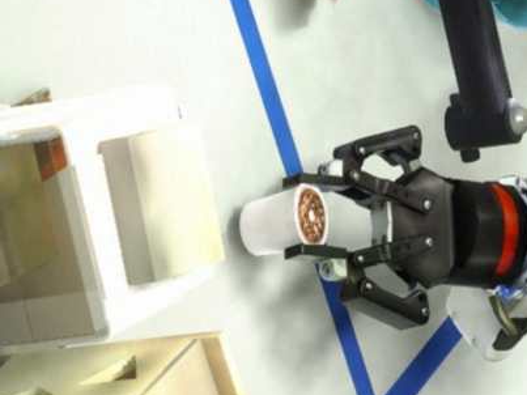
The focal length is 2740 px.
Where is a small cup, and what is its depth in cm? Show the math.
Location: (284, 225)
Opposite edges: (239, 227), (326, 210)
Size in the image = sqrt((326 - 239)^2 + (227 - 210)^2) = 89 px
Physical size: about 5.9 cm
Distance from the camera = focal length * physical size / size in the image = 2740 * 5.9 / 89 = 181.6 cm
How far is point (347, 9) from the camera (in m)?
2.01
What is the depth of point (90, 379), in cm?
151.5
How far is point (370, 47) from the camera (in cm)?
204.0
